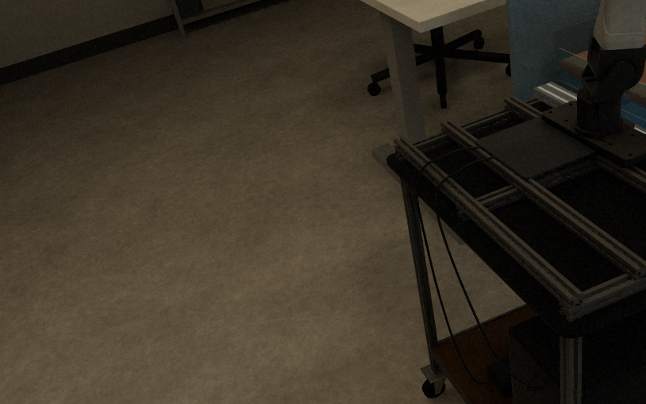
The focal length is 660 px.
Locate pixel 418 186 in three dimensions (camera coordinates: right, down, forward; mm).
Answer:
(160, -25, 1116)

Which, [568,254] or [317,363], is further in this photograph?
[317,363]

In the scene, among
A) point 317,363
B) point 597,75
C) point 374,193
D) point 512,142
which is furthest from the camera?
point 374,193

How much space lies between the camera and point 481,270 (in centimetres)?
187.0

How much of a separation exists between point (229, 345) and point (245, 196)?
765mm

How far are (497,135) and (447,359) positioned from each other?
1.754 ft

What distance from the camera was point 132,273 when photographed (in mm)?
2198

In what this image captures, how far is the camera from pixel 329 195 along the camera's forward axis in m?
2.35

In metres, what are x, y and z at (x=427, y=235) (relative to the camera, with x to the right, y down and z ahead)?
(0.321, 0.103, 2.049)

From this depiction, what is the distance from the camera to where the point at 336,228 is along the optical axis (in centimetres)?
217.6

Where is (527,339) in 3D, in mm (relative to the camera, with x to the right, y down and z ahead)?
(311, 209, 1017)

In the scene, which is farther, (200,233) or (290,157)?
(290,157)

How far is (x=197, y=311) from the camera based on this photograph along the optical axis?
1968mm

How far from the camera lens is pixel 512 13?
135.4 cm

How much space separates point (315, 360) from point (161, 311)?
55.8cm

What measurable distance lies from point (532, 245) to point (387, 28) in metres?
1.14

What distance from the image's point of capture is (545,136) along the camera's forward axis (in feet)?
3.57

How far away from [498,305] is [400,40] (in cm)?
79.5

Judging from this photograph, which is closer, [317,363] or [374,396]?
[374,396]

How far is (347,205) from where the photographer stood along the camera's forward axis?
2.27 meters

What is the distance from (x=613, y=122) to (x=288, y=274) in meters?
1.20

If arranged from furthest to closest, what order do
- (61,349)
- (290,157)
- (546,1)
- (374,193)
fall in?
(290,157), (374,193), (61,349), (546,1)

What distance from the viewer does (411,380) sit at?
62.84 inches
